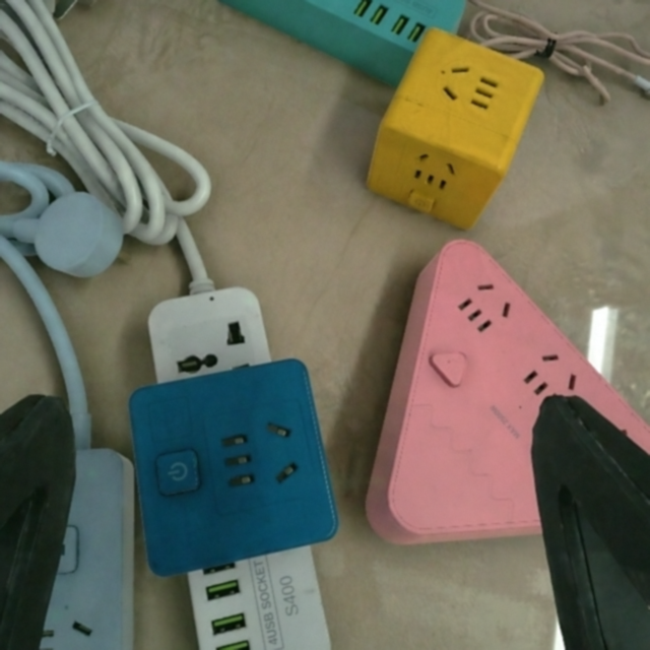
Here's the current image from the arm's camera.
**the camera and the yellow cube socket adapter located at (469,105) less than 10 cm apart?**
No.

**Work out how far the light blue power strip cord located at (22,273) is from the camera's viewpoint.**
0.286 m.

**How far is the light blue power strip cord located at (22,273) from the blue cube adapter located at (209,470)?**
0.150 m.

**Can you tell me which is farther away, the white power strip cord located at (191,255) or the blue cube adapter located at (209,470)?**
The white power strip cord.

